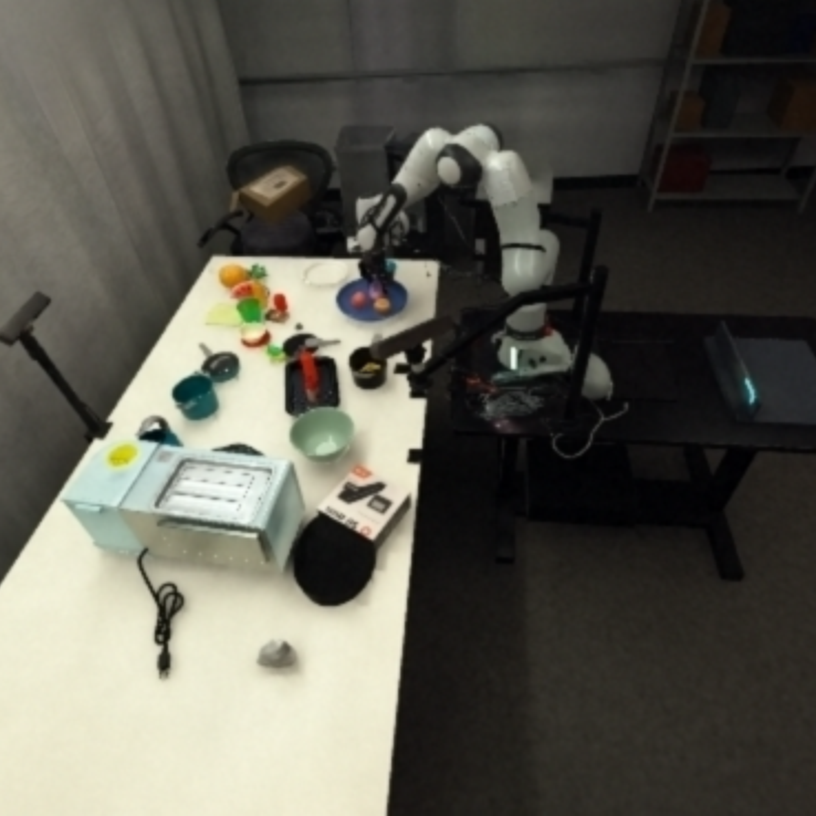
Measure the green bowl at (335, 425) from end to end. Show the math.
True size ≈ 16.0 cm
Edge pixels: (290, 435), (351, 435)
Size in the image = 351 − 290 = 61 px
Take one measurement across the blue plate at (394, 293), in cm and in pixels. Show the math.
True size ≈ 24.8 cm
Edge pixels: (336, 298), (406, 303)
Size in the image = √((406 − 336)² + (303 − 298)²) = 70 px
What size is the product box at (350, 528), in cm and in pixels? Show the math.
True size ≈ 31.9 cm
Edge pixels: (311, 598), (380, 477)
Size in the image = √((380 − 311)² + (598 − 477)²) = 139 px
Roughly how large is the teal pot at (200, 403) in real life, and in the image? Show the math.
True size ≈ 10.9 cm
Edge pixels: (175, 404), (214, 389)
Size in the image = √((214 − 175)² + (404 − 389)²) = 42 px
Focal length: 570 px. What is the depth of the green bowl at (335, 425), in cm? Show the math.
Depth = focal length × true size ÷ size in the image = 570 × 16.0 ÷ 61 = 149.5 cm
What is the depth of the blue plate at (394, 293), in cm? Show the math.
Depth = focal length × true size ÷ size in the image = 570 × 24.8 ÷ 70 = 201.9 cm
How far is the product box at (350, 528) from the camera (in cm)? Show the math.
Depth = focal length × true size ÷ size in the image = 570 × 31.9 ÷ 139 = 130.8 cm
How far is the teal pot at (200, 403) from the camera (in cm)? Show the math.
Depth = focal length × true size ÷ size in the image = 570 × 10.9 ÷ 42 = 147.9 cm
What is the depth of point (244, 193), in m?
2.635
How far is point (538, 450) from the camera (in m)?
2.280
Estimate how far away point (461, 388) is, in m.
1.736
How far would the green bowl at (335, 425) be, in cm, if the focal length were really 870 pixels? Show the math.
Depth = focal length × true size ÷ size in the image = 870 × 16.0 ÷ 61 = 228.2 cm
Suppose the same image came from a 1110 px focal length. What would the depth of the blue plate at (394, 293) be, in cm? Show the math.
Depth = focal length × true size ÷ size in the image = 1110 × 24.8 ÷ 70 = 393.3 cm
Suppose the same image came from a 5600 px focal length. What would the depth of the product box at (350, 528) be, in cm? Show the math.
Depth = focal length × true size ÷ size in the image = 5600 × 31.9 ÷ 139 = 1285.2 cm
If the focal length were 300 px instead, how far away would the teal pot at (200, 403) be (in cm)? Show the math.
Depth = focal length × true size ÷ size in the image = 300 × 10.9 ÷ 42 = 77.9 cm
